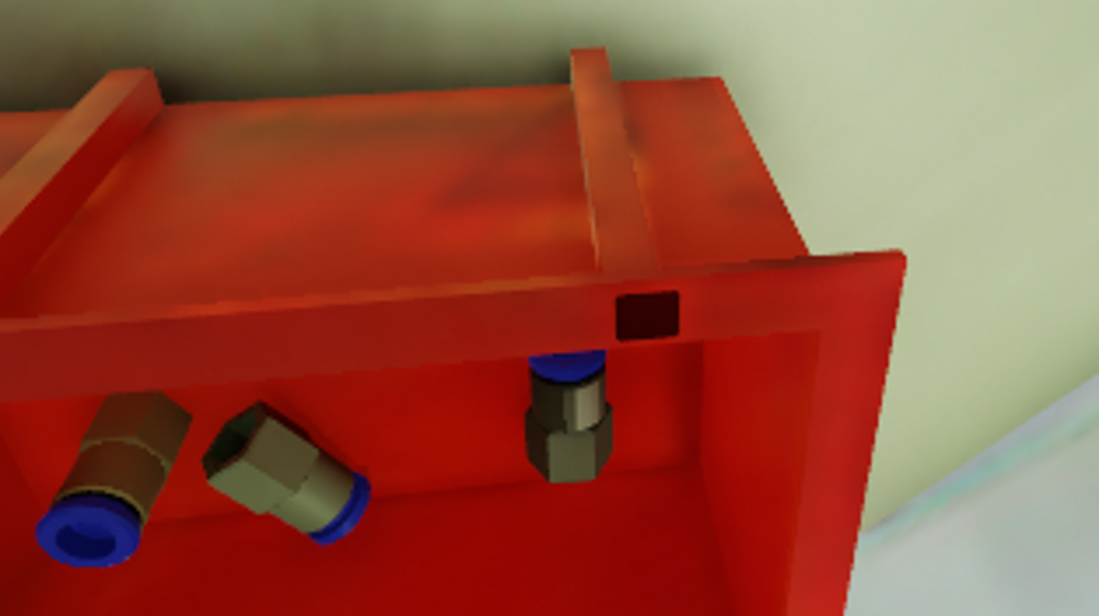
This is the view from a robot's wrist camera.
Please estimate the real-world length of the pipe connector located at column 260, row 481, taking its longest visible dimension.
Answer: ~32mm
